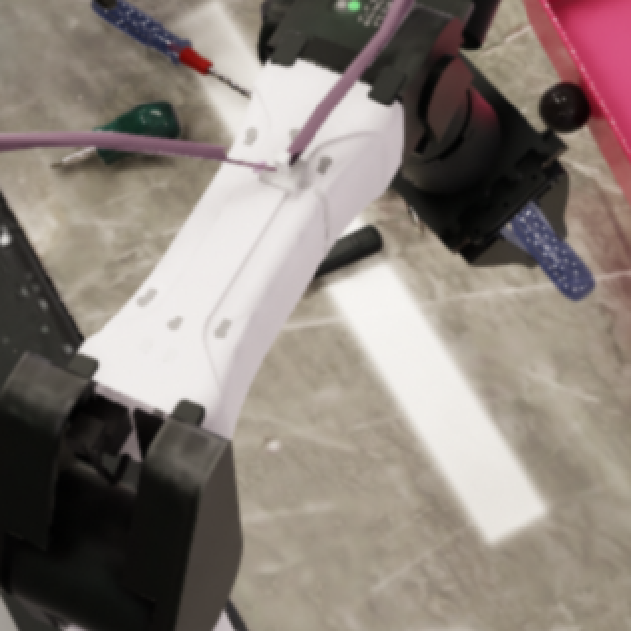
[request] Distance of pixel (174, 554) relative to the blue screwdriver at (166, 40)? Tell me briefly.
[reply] approx 0.67 m
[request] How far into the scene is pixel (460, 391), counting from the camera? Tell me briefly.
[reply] Around 1.23 m.
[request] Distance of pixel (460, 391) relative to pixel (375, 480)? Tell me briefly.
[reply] Around 0.08 m.
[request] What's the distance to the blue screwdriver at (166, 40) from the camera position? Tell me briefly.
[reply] It's roughly 1.33 m from the lens.
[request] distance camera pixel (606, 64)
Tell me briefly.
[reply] Approximately 1.16 m.
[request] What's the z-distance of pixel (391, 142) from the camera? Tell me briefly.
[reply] I'd say 0.81 m.
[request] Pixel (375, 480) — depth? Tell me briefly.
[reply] Depth: 1.21 m.
